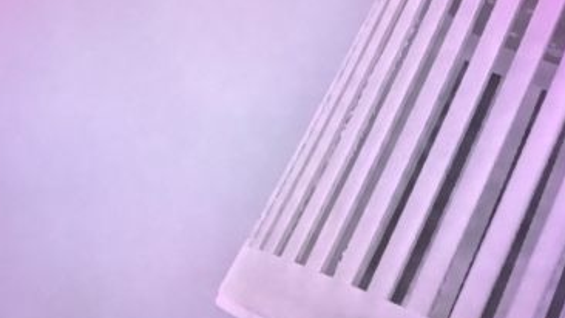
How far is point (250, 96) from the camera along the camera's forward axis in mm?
249

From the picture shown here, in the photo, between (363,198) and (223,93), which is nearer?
(363,198)

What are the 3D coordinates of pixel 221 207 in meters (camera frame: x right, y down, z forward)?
(-0.017, 0.014, 0.241)

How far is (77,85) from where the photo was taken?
0.884 ft

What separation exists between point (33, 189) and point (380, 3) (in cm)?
14.2

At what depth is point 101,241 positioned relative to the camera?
0.818 ft

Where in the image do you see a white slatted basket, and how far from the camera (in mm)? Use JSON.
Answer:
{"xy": [494, 17], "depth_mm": 137}

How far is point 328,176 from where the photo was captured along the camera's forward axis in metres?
0.15

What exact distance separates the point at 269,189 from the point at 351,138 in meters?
0.09

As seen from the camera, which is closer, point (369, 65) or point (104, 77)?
point (369, 65)

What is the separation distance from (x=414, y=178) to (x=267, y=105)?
0.05m

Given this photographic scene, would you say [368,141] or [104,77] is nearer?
[368,141]

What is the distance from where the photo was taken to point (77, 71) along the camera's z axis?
27.1 centimetres

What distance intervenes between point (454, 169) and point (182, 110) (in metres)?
0.08

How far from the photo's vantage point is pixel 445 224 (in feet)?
0.41

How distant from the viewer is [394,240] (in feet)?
0.42

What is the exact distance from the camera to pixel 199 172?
0.808ft

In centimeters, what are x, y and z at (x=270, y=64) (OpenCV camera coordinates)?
(-0.3, -2.8, 25.0)
